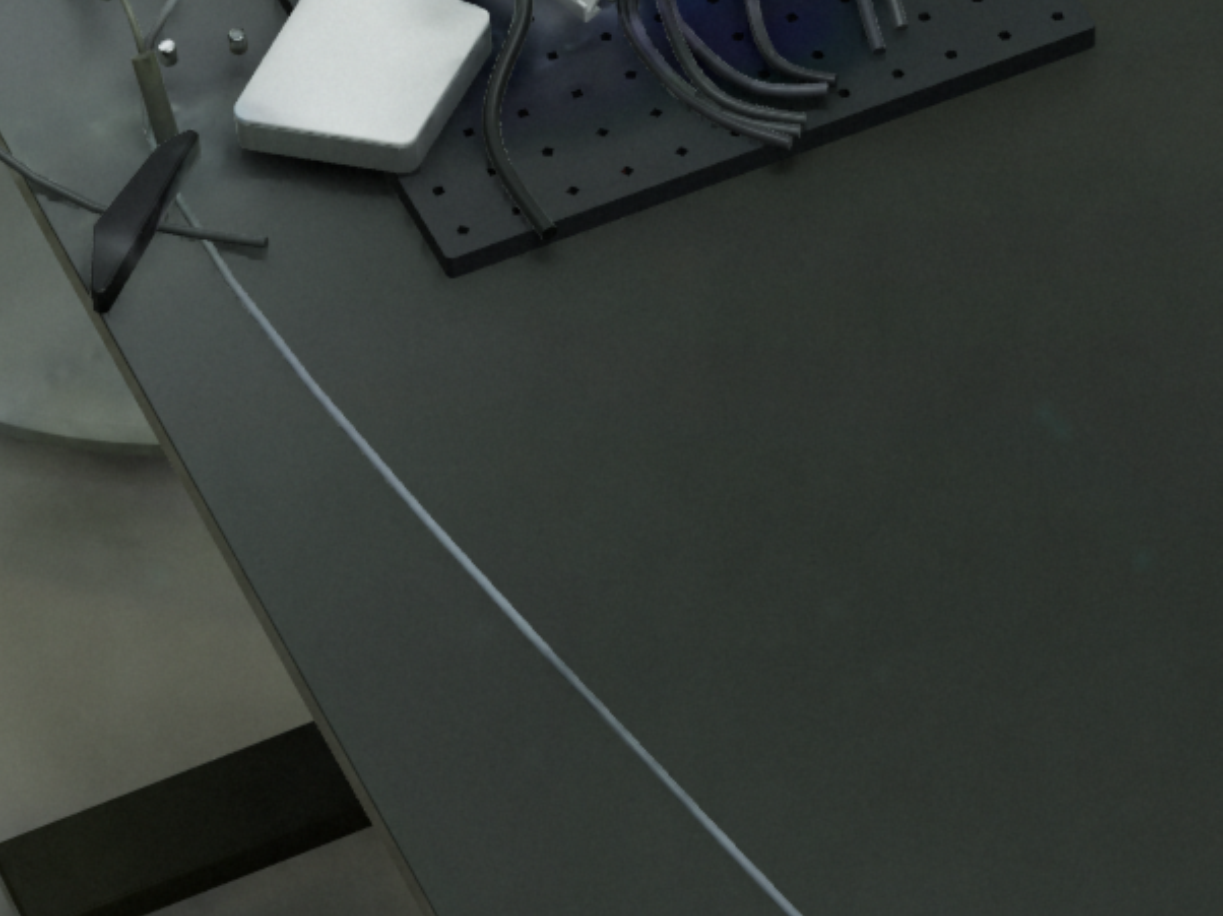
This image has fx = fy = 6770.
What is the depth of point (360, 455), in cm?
277.9
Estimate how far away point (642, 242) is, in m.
2.848
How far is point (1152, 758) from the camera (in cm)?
263.5
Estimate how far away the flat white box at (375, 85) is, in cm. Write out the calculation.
True size: about 8.5 cm
Opposite edges: (282, 28), (442, 127)
Size in pixels = sqrt((442 - 282)^2 + (127 - 28)^2) = 188 px
Depth = focal length * true size / size in pixels = 6770 * 8.5 / 188 = 306.1 cm
